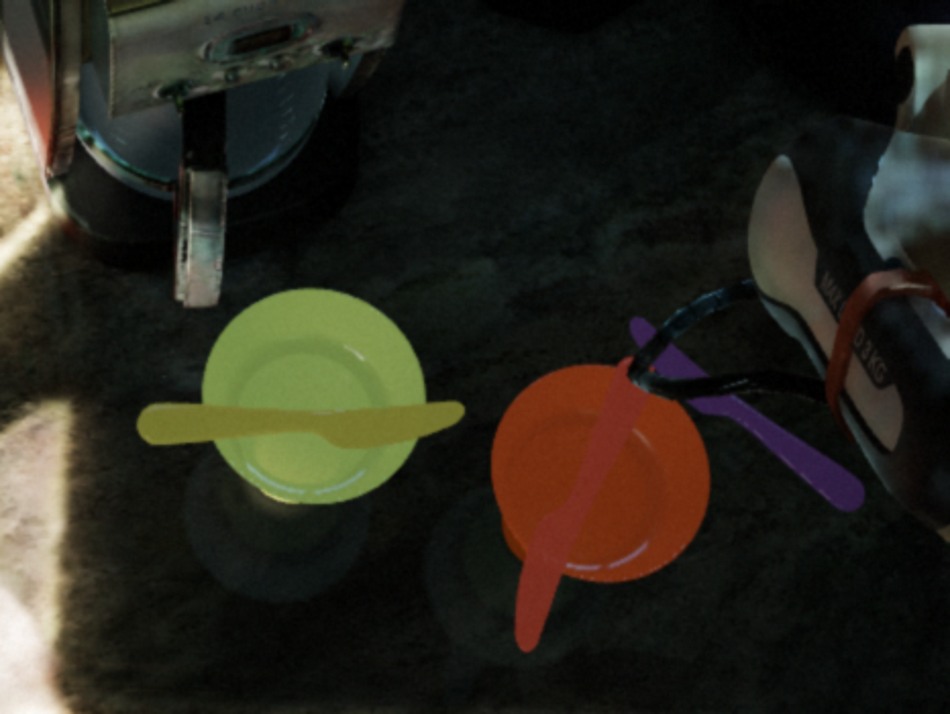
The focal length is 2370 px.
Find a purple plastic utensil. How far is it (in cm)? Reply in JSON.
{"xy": [834, 484], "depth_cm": 141.4}
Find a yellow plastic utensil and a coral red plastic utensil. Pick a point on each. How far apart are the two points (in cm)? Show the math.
Yellow plastic utensil: pixel (239, 423), depth ≈ 125.5 cm
Coral red plastic utensil: pixel (529, 608), depth ≈ 124.3 cm
Offset in the image plane ≈ 18.0 cm
Depth offset = 125.5 - 124.3 = 1.2 cm
Straight-line distance = √(offset in the image plane² + depth offset²) = √(18.0² + 1.2²) = 18.0 cm
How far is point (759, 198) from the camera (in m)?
1.07
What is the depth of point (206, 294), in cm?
133.0
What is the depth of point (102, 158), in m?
1.36
